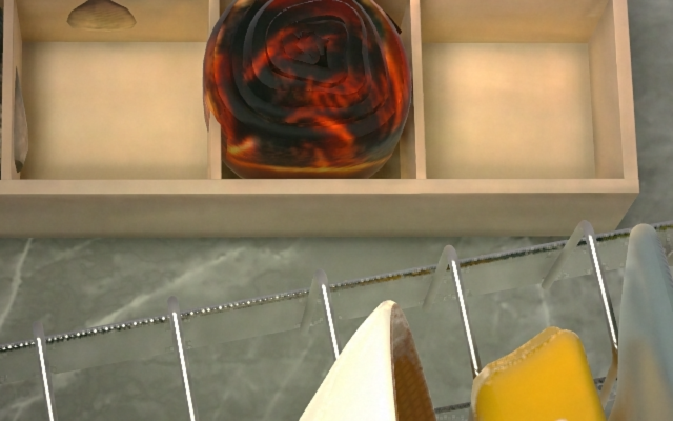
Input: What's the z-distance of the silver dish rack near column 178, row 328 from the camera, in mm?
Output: 474 mm
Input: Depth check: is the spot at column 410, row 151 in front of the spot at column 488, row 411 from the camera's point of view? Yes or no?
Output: no
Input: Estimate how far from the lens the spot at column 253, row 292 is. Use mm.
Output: 887 mm
